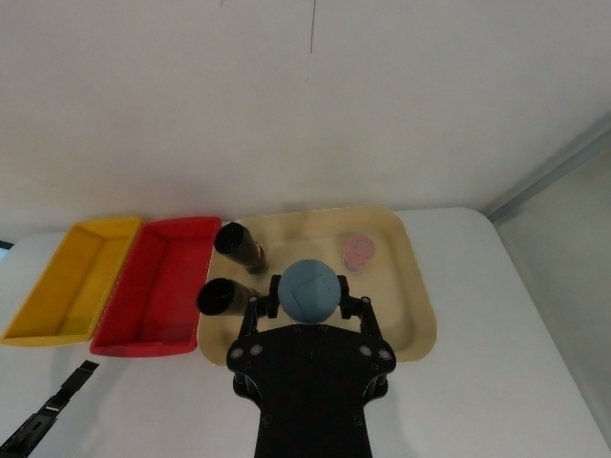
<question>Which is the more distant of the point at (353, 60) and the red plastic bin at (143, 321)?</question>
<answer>The red plastic bin at (143, 321).</answer>
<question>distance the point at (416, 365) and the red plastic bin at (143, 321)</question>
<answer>51.4 centimetres.</answer>
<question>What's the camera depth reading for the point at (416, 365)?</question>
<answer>30.3 centimetres.</answer>
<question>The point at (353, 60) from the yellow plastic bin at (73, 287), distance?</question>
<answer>68.5 centimetres.</answer>
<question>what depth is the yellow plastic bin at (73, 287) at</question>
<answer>42.2 centimetres.</answer>
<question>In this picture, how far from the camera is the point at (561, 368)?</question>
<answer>28.2 centimetres.</answer>
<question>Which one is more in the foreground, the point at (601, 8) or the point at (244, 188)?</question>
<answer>The point at (601, 8).</answer>
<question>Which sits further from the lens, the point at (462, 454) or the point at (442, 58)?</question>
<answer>The point at (462, 454).</answer>
